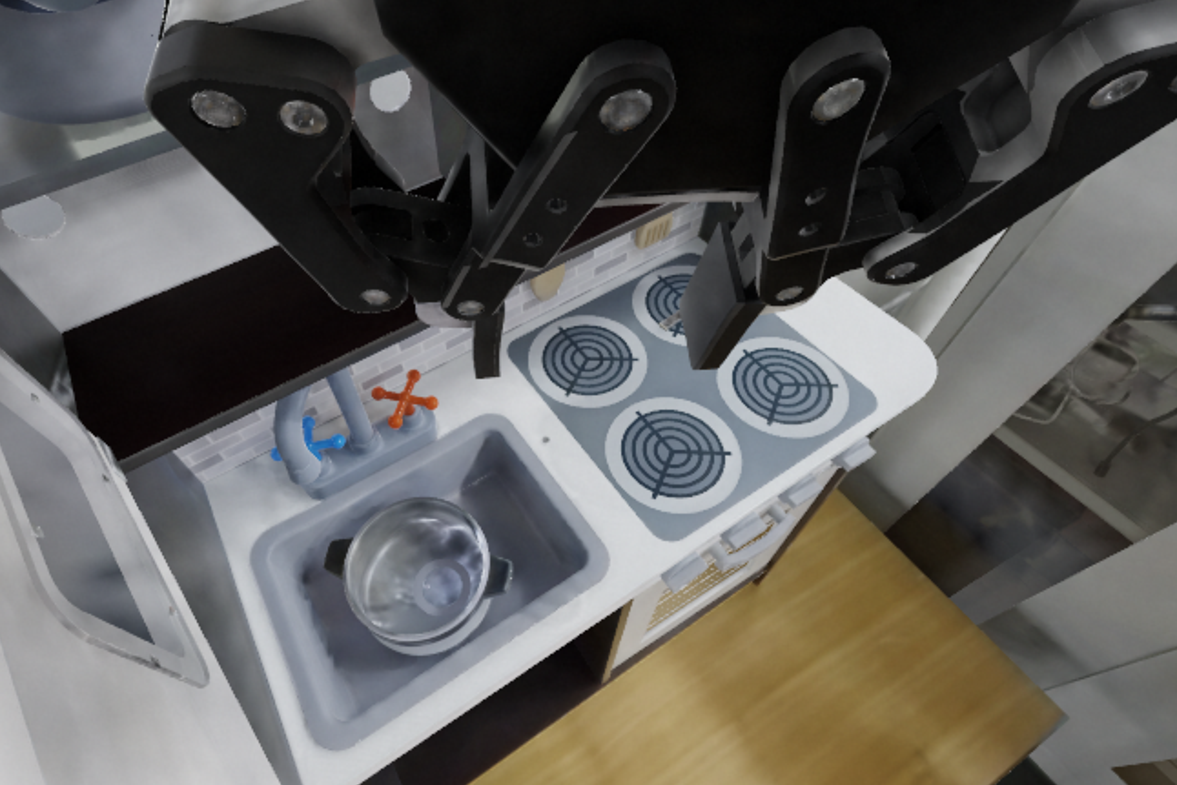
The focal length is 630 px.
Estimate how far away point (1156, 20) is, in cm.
7.7
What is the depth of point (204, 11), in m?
0.074
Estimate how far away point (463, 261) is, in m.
0.110
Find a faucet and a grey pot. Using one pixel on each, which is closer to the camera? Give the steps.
Faucet: pixel (305, 468), depth ≈ 43.6 cm
Grey pot: pixel (383, 560), depth ≈ 58.3 cm
Depths: 43.6 < 58.3
Answer: faucet
